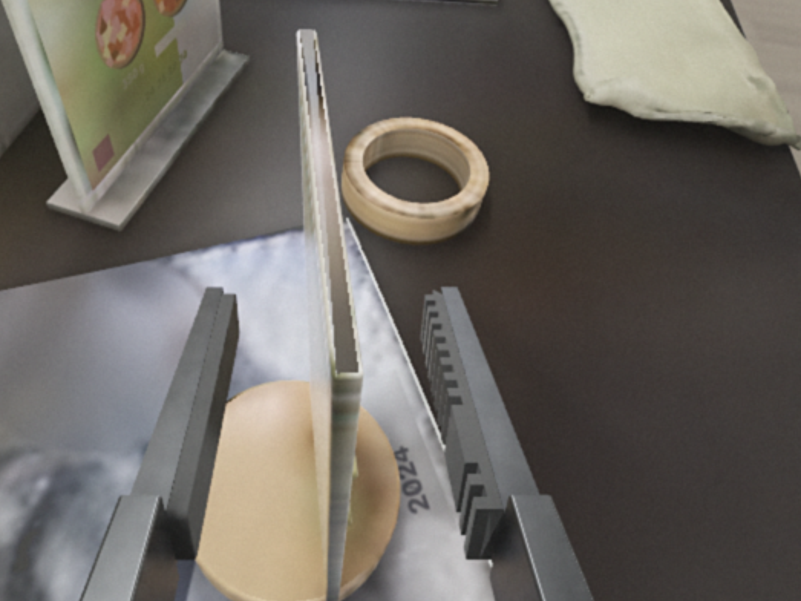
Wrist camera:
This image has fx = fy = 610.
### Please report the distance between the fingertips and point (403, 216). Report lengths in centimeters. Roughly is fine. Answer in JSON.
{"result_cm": 27}

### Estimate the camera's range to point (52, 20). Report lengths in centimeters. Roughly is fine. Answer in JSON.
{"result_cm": 32}

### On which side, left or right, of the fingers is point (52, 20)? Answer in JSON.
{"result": "left"}

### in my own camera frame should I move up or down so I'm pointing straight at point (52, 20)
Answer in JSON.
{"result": "up"}

